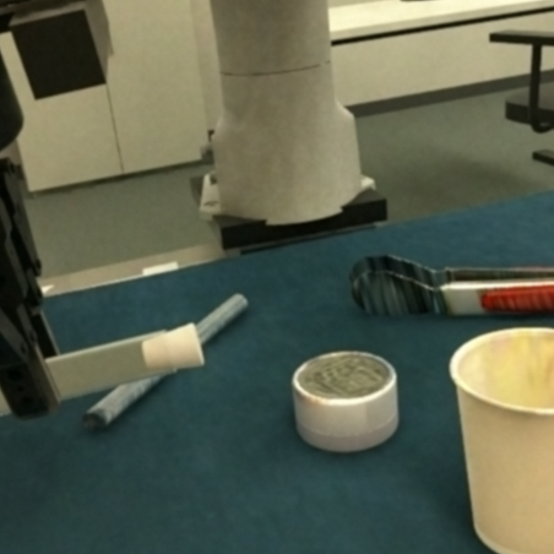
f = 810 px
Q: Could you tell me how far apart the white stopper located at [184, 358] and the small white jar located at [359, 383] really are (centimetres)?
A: 12.4
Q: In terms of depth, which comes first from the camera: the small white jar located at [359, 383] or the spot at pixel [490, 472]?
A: spot at pixel [490, 472]
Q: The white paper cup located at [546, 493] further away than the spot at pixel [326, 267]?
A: No.
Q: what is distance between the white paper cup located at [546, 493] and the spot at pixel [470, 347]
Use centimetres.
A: 7.3
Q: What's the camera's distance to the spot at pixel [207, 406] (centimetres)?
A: 52.0
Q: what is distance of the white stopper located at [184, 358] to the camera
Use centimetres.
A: 38.3
